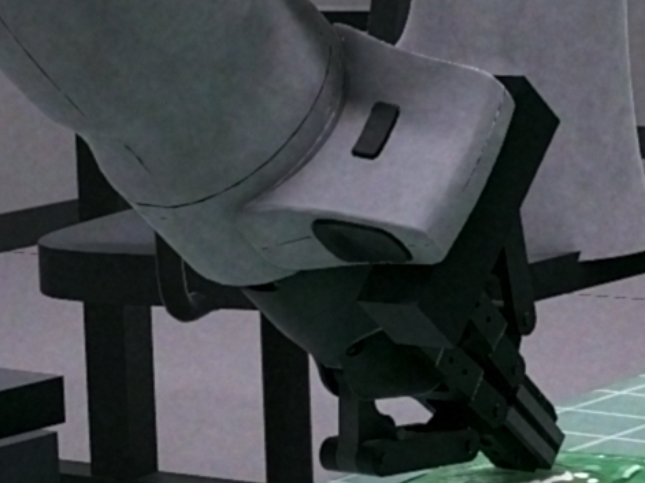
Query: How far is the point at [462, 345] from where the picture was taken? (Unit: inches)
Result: Approximately 46.5 in.
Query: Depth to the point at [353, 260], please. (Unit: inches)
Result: Approximately 41.7 in.
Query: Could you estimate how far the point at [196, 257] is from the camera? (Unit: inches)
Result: Approximately 42.8 in.
